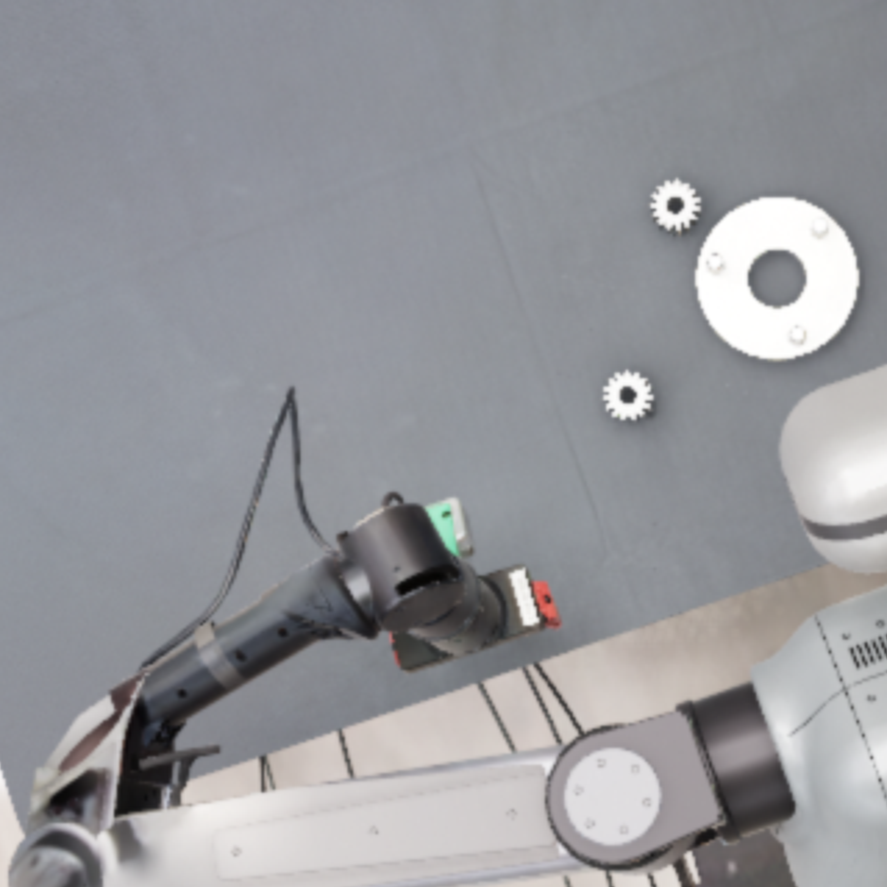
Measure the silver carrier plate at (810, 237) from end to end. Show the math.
Physical span ≈ 13.7 cm
Edge pixels: (777, 198), (777, 358)
Span in pixels = 358 - 198 = 160 px
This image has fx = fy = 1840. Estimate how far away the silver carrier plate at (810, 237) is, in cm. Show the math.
Depth = focal length · physical span / span in pixels = 1840 · 13.7 / 160 = 157.6 cm
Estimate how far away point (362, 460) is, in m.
1.598
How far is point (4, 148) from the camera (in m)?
1.599
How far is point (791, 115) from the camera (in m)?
1.580
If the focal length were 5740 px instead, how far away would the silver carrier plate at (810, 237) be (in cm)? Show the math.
Depth = focal length · physical span / span in pixels = 5740 · 13.7 / 160 = 491.5 cm
